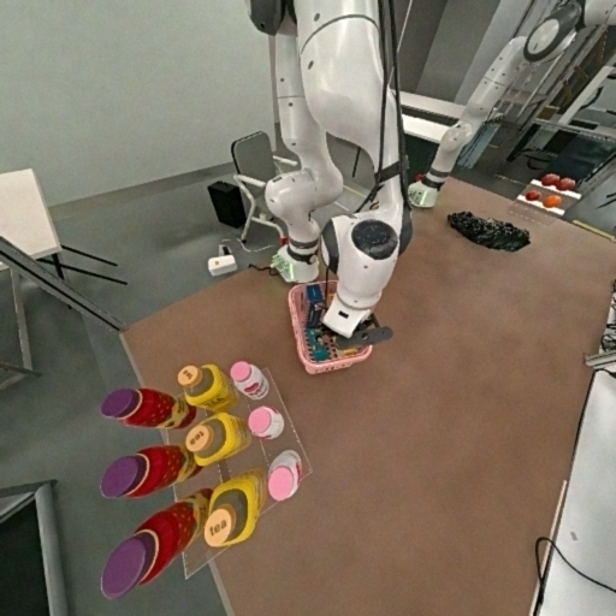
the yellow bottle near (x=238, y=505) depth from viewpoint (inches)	9.9
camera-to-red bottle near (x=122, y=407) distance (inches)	9.9
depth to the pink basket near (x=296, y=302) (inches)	26.4
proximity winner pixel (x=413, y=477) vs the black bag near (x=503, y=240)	pixel (x=413, y=477)
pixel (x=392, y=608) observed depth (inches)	14.8
